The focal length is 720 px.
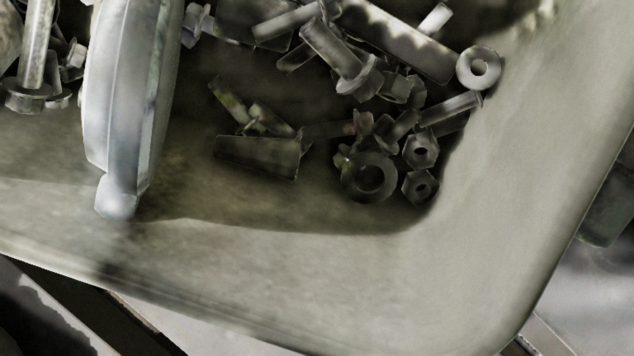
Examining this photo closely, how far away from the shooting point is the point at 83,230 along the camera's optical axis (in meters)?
0.150

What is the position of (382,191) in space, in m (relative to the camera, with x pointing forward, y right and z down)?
(0.184, 0.017, 0.003)

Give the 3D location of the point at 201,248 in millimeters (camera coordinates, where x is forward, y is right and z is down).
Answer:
(155, -25, 15)

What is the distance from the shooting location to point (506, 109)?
158 mm

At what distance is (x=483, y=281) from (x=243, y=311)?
4.9 centimetres

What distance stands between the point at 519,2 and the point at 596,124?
0.175 ft

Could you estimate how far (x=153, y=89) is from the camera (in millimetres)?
138

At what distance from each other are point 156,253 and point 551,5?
0.319 feet

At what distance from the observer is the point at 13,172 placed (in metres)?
0.157

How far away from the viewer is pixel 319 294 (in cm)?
15.4

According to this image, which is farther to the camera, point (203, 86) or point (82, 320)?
point (82, 320)

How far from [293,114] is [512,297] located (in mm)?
78

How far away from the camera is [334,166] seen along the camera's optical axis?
0.191 m

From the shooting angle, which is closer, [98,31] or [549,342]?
[98,31]

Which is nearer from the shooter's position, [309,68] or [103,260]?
[103,260]

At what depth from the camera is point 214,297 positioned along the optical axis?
14.5 cm

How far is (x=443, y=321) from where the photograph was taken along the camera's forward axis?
0.490ft
